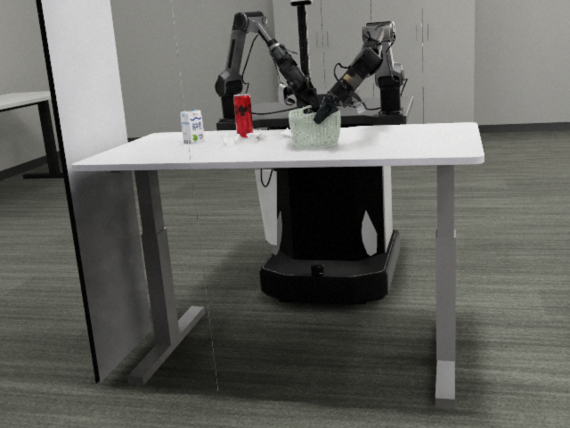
The green basket at [300, 140] vs the surface at [71, 266]: is the first one farther from the camera?
a) No
b) Yes
Answer:
a
For this image, is the camera closer to the surface at [44, 40] or not, when compared with the surface at [172, 258]?
a) Yes
b) No
Answer:
a
Which is farther from the spot the photo was taken from, the surface at [289, 299] or the surface at [419, 414]?
a) the surface at [289, 299]
b) the surface at [419, 414]
Answer:
a
